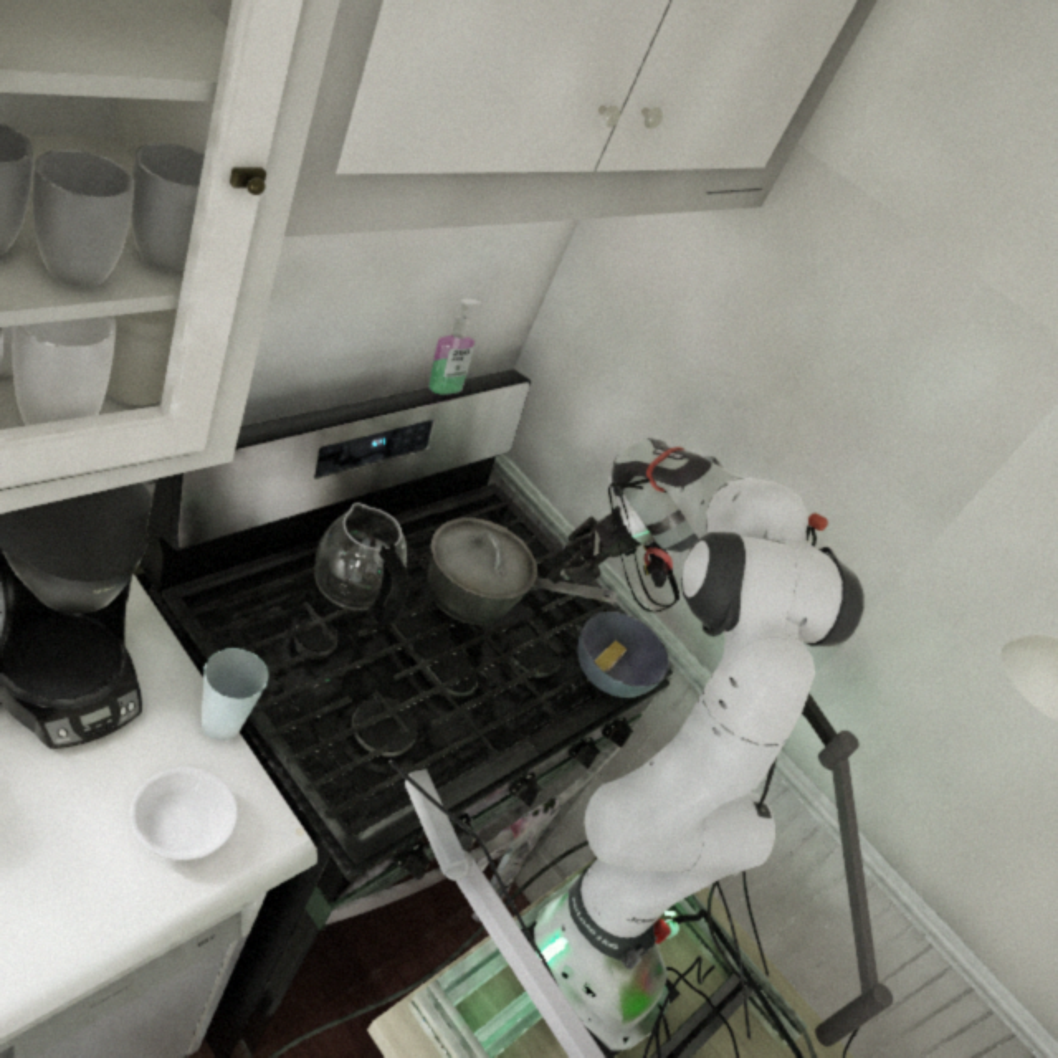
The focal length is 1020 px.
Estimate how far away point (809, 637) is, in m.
1.192
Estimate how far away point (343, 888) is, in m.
1.480
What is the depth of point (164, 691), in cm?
152.3
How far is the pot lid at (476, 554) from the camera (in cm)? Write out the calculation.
Physical span: about 19.5 cm
Edges: (434, 533), (533, 583)
Span in the image = sqrt((533 - 434)^2 + (583 - 533)^2) = 111 px
Distance = focal length * physical span / span in the image = 1020 * 19.5 / 111 = 179.2 cm
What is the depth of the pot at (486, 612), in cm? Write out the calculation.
Physical span: about 15.2 cm
Edges: (427, 578), (507, 612)
Span in the image = sqrt((507 - 427)^2 + (612 - 578)^2) = 87 px
Distance = focal length * physical span / span in the image = 1020 * 15.2 / 87 = 178.2 cm
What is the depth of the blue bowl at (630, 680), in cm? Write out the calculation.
Physical span: about 17.3 cm
Edges: (586, 620), (653, 687)
Span in the image = sqrt((653 - 586)^2 + (687 - 620)^2) = 95 px
Distance = focal length * physical span / span in the image = 1020 * 17.3 / 95 = 185.7 cm
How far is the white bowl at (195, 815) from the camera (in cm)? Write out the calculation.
Physical span: about 13.6 cm
Edges: (131, 813), (237, 813)
Span in the image = 237 - 131 = 106 px
Distance = focal length * physical span / span in the image = 1020 * 13.6 / 106 = 130.9 cm
